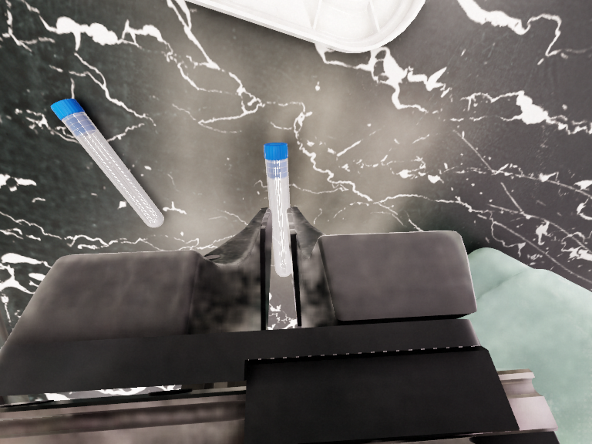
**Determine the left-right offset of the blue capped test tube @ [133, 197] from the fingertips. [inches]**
About 3.7 in left.

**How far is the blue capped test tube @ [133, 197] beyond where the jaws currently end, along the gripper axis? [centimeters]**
1.6 cm more.

